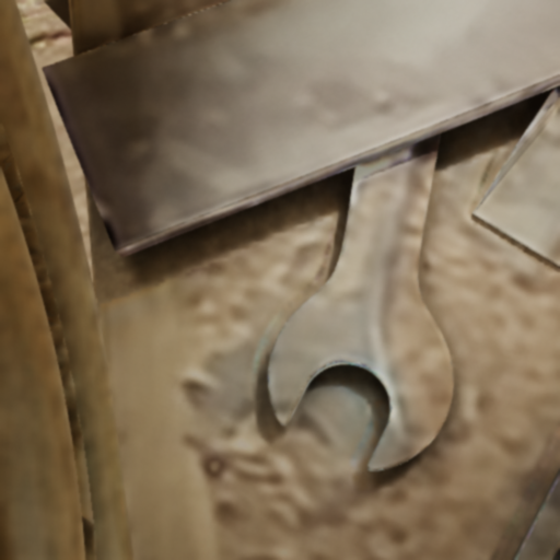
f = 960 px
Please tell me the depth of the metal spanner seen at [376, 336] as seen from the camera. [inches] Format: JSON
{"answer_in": 9.5}

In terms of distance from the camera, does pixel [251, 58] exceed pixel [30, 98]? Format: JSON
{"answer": true}

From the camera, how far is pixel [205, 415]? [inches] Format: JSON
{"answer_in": 9.9}

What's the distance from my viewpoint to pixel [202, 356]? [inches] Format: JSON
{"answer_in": 10.0}

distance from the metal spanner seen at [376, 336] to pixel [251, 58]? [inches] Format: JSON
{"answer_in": 3.1}

